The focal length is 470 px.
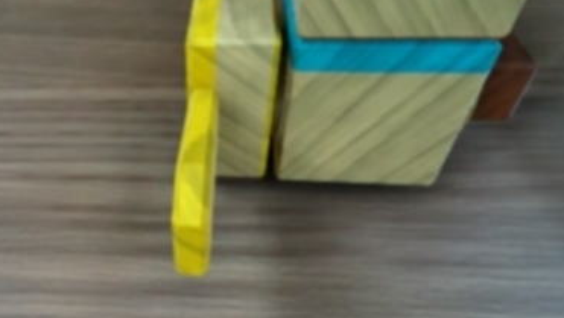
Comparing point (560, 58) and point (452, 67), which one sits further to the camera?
point (560, 58)

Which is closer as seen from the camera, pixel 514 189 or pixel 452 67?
pixel 452 67

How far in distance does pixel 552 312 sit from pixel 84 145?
102 millimetres

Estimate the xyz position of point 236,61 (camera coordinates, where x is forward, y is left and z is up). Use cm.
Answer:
(8.3, 0.9, 1.6)

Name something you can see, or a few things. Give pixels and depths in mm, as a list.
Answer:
- short rotor (236, 133): 93 mm

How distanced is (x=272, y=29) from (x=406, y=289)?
0.055 m

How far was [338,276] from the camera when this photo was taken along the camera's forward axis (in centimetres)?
9.8

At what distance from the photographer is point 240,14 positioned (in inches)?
3.46

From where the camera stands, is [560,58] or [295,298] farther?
[560,58]

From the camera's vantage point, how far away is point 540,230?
0.111 metres

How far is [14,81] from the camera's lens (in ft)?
0.396

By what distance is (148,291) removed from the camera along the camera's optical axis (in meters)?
0.089

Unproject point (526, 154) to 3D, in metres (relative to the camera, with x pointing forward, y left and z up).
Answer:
(0.123, -0.052, 0.000)

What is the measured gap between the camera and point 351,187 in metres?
0.112

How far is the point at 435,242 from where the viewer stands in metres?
0.106

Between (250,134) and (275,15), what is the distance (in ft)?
0.071

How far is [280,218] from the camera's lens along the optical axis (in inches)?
4.11
